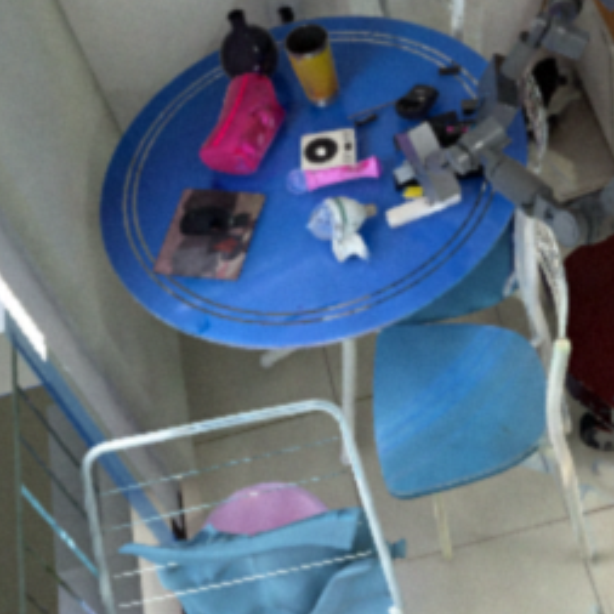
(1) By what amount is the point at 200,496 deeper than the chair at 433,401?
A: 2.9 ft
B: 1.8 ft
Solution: B
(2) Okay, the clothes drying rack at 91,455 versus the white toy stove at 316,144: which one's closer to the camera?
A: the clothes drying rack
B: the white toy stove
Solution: A
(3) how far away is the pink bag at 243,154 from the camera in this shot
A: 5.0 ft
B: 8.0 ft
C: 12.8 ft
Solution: B
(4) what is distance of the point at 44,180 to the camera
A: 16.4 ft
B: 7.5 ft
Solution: B
